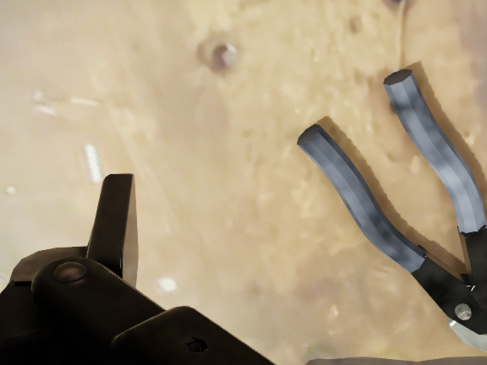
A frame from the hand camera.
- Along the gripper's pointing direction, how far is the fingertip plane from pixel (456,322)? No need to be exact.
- approximately 9 inches
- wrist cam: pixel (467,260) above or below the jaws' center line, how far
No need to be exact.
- down: 7 inches
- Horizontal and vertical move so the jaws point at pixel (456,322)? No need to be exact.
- right: 5 inches, down: 8 inches
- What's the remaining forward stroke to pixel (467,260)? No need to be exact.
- approximately 9 inches
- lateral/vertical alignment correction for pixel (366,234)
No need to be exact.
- right: 3 inches, down: 6 inches
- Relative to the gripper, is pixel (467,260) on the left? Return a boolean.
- false
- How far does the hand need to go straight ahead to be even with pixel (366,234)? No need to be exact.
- approximately 9 inches
